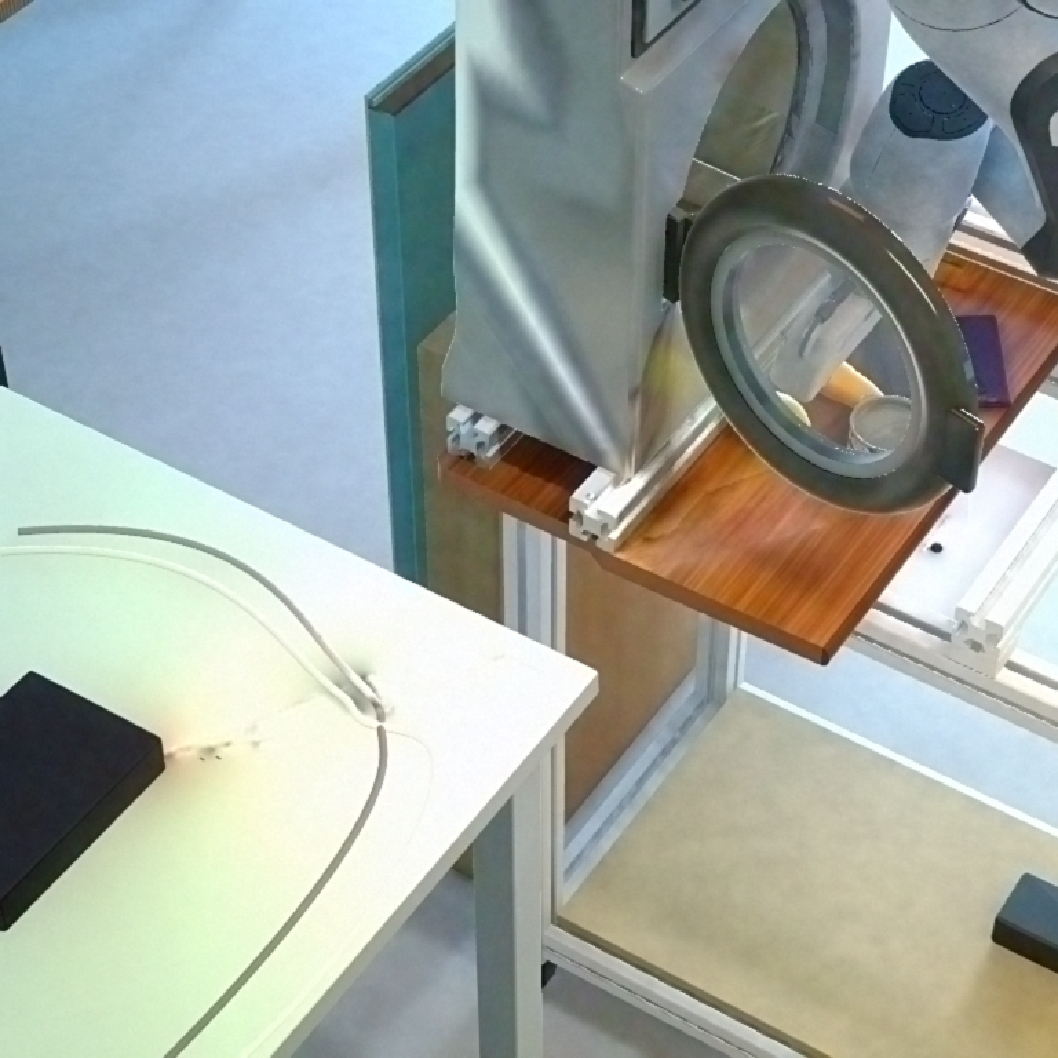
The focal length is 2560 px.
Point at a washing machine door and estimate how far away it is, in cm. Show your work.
Pixel: (850, 379)
Endpoints: (743, 179), (909, 510)
Apparent size = √((909 - 743)² + (510 - 179)²) = 370 px
Actual size ≈ 24.9 cm
Distance from the camera = focal length × actual size / apparent size = 2560 × 24.9 / 370 = 172.3 cm
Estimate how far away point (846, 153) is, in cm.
201.4
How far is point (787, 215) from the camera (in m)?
1.655
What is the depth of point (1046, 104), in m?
1.647
